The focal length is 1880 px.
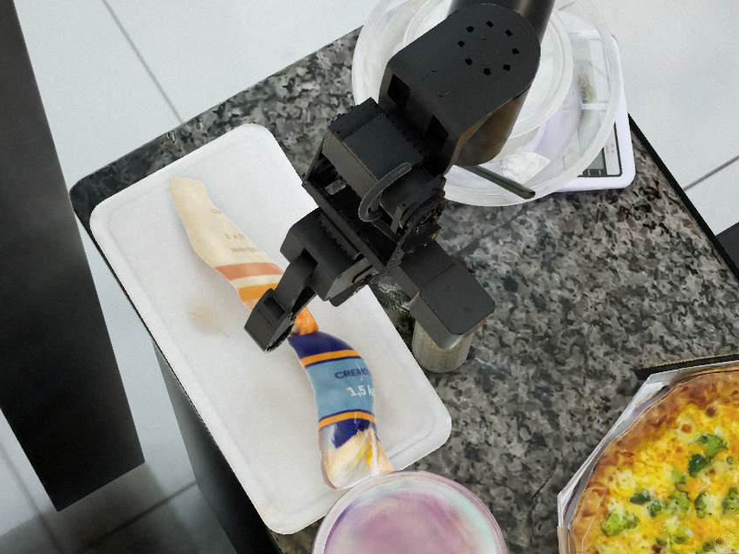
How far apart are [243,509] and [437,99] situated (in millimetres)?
722

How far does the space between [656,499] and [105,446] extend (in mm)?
894

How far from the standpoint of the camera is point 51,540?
249.9 centimetres

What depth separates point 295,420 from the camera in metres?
1.585

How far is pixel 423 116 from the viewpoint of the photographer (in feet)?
4.348

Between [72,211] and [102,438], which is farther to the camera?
[102,438]

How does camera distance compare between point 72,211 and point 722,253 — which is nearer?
point 72,211

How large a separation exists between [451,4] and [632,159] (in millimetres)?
417

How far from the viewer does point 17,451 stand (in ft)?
8.316

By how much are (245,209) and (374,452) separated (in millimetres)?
255

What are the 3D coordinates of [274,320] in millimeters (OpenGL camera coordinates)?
(-75, -34, -1473)

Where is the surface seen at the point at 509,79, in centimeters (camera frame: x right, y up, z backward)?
(9.9, 13.9, -132.0)

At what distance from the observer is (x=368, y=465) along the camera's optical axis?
1.532 meters

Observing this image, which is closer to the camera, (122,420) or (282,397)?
(282,397)

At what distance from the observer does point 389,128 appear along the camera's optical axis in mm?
1346

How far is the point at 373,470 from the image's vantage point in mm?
1539

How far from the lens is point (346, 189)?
1.426 metres

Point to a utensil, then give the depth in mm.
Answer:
(525, 194), 1652 mm
